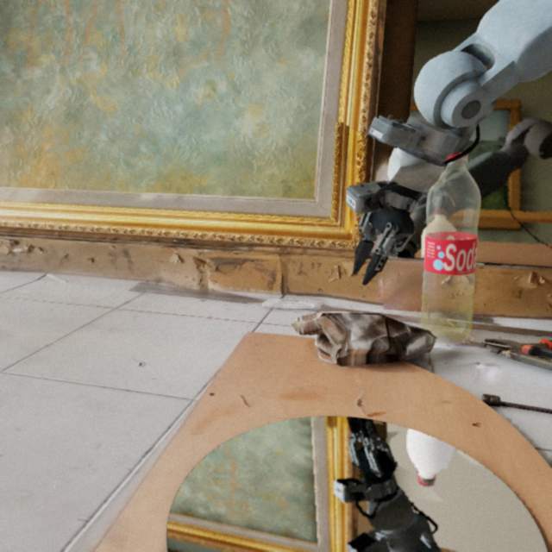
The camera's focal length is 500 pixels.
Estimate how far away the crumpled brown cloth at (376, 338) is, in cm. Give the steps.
Real size ≈ 19.8 cm
Opposite edges: (315, 338), (437, 338)
Apparent size = 437 - 315 = 122 px
Depth = focal length × real size / apparent size = 500 × 19.8 / 122 = 81.1 cm
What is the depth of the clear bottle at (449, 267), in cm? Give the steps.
Real size ≈ 29.6 cm
Opposite edges: (446, 344), (455, 164)
Apparent size = √((455 - 446)² + (344 - 164)²) = 180 px
Depth = focal length × real size / apparent size = 500 × 29.6 / 180 = 82.2 cm
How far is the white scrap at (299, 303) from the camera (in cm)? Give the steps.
Real size ≈ 12.7 cm
Opposite edges: (263, 303), (324, 303)
Apparent size = 324 - 263 = 61 px
Depth = focal length × real size / apparent size = 500 × 12.7 / 61 = 104.1 cm
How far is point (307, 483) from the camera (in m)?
0.49
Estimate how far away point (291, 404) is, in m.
0.64
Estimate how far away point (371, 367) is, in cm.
75.0
